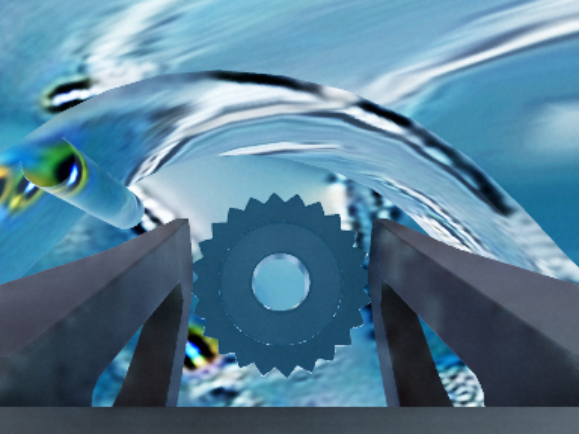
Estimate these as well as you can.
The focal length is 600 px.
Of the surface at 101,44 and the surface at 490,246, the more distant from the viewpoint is the surface at 101,44.
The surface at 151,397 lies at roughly 10cm from the camera.
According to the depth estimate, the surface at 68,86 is 16cm from the camera.
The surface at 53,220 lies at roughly 14cm from the camera.
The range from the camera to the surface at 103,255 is 8cm.
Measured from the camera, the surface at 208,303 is 13cm away.
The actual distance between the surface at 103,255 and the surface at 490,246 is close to 8cm.
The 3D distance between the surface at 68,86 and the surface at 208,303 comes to 7cm.
